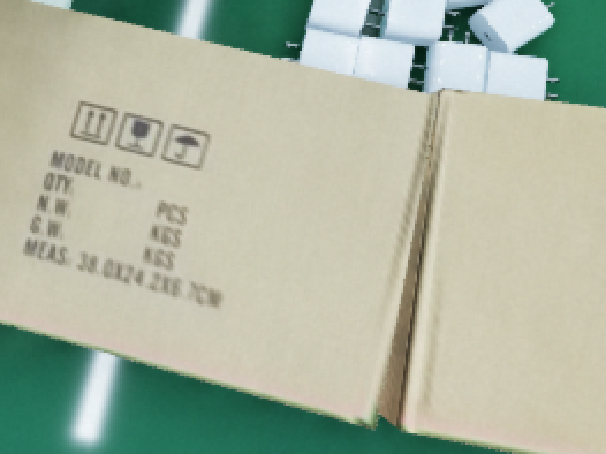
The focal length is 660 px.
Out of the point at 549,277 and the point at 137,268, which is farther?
the point at 549,277

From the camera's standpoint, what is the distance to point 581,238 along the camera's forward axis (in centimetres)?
51.0

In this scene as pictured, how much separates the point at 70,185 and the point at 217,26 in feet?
0.645

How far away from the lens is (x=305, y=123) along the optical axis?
1.637ft

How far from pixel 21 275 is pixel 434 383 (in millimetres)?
298

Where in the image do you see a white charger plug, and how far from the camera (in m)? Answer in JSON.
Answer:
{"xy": [374, 51], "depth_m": 0.548}

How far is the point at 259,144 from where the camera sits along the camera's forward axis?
1.614 feet

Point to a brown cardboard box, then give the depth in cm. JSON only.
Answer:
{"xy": [231, 194], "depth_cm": 48.5}

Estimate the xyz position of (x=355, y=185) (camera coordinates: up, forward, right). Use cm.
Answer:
(3.1, 49.9, 3.4)

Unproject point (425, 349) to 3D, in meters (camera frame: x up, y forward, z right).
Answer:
(-0.082, 0.490, 0.078)

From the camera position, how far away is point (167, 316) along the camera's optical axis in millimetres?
469

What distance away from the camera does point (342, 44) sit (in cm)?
54.5

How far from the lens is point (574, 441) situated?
0.495 m

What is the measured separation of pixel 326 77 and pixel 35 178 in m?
0.229

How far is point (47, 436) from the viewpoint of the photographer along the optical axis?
1.671 feet

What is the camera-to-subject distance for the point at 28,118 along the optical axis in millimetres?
468

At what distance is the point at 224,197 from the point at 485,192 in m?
0.181
